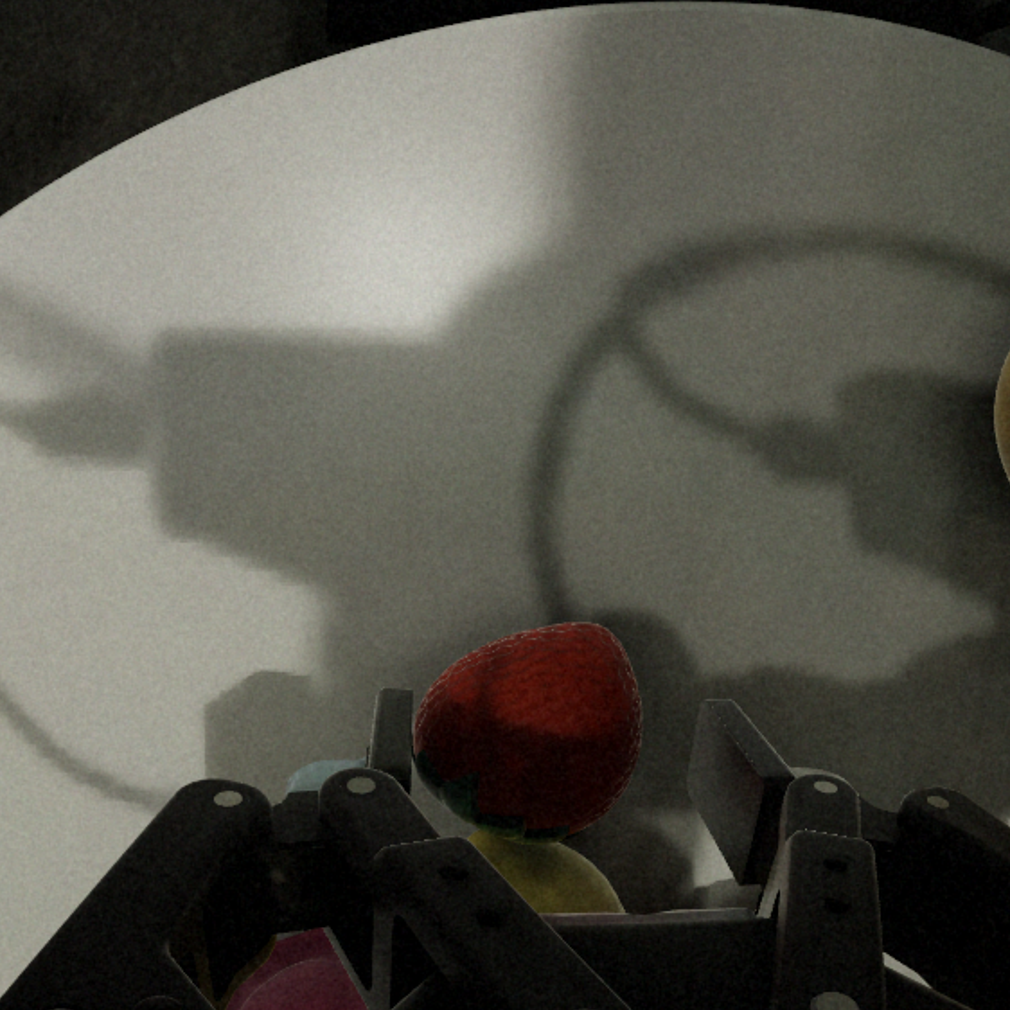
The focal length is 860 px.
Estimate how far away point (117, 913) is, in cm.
8.6
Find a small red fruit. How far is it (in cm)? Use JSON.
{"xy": [536, 759], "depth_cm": 15.3}
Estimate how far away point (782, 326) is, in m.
0.18
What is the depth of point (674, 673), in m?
0.20
